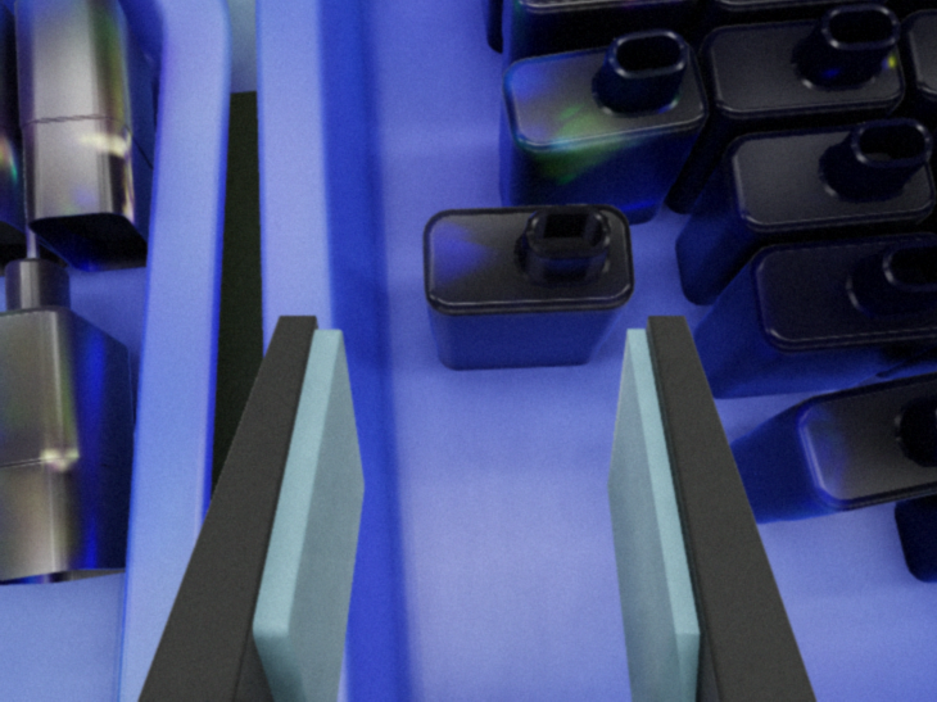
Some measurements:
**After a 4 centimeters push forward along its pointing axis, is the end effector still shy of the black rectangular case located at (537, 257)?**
yes

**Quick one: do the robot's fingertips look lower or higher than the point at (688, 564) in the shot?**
higher

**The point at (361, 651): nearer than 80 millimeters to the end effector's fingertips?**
no

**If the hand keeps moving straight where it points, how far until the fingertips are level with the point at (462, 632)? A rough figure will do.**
approximately 4 centimeters

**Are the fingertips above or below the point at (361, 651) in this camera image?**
above

